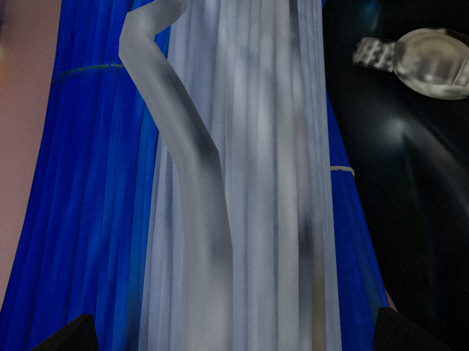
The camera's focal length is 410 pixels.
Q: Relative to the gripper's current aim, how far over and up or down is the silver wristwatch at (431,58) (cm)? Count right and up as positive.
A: (7.6, 6.2)
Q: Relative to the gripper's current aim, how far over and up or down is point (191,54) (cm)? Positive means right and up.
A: (-1.5, 6.5)
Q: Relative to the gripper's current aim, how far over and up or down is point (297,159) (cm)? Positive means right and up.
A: (1.8, 4.1)
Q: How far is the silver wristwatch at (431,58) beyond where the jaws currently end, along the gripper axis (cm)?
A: 7.7
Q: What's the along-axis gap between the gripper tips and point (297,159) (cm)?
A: 2.2
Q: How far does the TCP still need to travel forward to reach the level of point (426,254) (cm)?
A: 4.4
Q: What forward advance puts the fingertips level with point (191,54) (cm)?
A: 5.9
